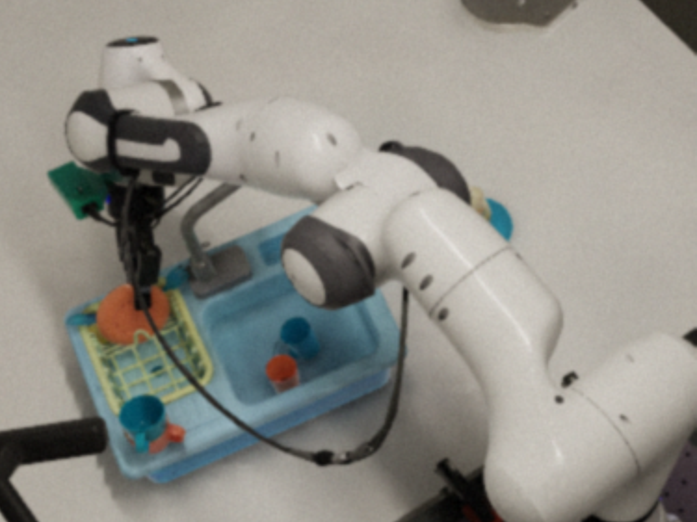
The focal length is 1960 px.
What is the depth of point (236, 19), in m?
2.948
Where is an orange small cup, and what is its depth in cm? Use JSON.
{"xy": [281, 368], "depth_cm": 252.0}
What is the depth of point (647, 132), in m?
2.682
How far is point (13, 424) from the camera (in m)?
2.634
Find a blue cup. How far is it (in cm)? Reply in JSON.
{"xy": [140, 426], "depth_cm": 244.7}
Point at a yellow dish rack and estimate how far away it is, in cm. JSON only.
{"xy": [88, 337], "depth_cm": 255.8}
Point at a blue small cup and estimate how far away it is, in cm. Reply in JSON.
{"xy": [309, 346], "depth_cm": 252.2}
